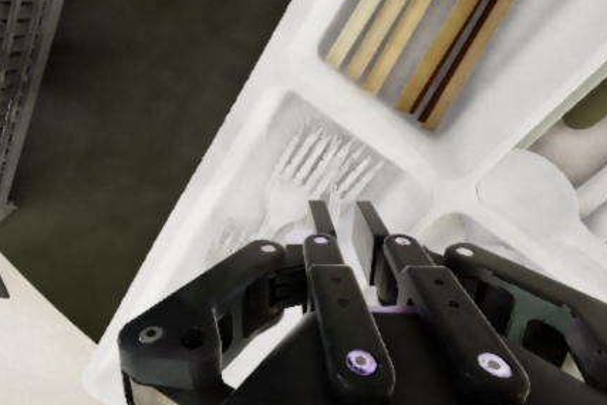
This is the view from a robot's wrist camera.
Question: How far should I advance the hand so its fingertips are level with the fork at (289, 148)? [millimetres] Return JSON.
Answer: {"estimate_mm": 39}

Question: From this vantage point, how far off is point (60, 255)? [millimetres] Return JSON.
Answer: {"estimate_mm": 292}

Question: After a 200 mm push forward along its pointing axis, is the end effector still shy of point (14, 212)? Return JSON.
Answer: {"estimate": false}

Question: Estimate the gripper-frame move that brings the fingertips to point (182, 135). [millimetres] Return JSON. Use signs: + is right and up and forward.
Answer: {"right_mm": -85, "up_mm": 25, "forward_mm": 65}

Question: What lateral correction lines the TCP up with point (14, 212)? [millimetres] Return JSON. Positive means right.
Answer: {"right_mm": -228}

